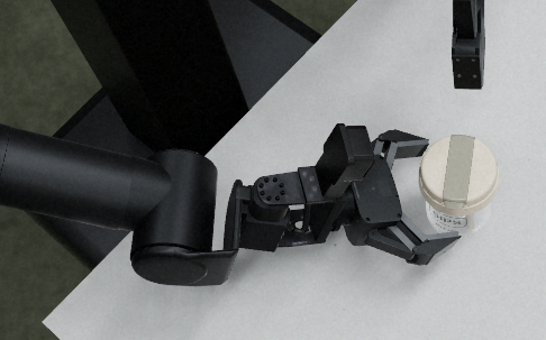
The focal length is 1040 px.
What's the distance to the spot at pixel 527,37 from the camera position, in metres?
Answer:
1.242
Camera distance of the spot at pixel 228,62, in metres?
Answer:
1.579
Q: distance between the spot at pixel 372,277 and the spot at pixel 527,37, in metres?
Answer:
0.355
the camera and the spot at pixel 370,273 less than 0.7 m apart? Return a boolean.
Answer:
false
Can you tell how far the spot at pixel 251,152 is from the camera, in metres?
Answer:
1.233
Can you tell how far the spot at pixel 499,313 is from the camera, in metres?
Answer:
1.100
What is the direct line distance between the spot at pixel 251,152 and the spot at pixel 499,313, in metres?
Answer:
0.346
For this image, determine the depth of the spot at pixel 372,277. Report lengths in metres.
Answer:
1.141
